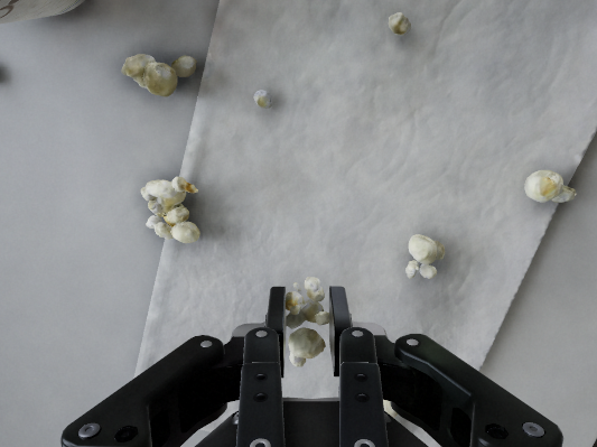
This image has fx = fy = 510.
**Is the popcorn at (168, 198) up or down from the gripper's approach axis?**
up

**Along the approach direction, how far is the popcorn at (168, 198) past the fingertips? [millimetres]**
25

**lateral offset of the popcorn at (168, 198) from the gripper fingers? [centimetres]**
left: 6.4

